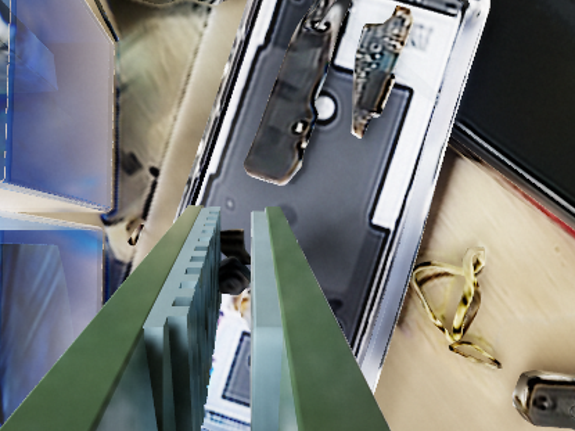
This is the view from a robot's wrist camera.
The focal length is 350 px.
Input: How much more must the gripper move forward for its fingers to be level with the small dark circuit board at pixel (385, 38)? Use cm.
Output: Approximately 5.4 centimetres
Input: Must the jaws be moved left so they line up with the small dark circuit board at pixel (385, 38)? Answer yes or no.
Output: No
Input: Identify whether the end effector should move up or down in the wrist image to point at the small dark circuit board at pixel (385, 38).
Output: Up
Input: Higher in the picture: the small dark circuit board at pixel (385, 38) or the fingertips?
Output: The small dark circuit board at pixel (385, 38)
